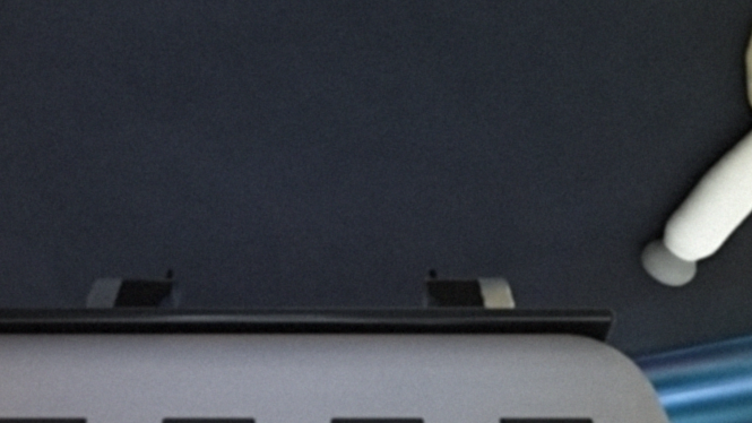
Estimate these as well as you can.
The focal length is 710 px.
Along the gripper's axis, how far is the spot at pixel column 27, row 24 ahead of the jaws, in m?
approximately 0.148 metres
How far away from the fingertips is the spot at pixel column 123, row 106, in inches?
approximately 6.8 inches
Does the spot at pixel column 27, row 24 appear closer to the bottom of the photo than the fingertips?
no
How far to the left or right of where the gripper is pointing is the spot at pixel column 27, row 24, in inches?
left: 4.2 inches
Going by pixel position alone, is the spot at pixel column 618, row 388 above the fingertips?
no
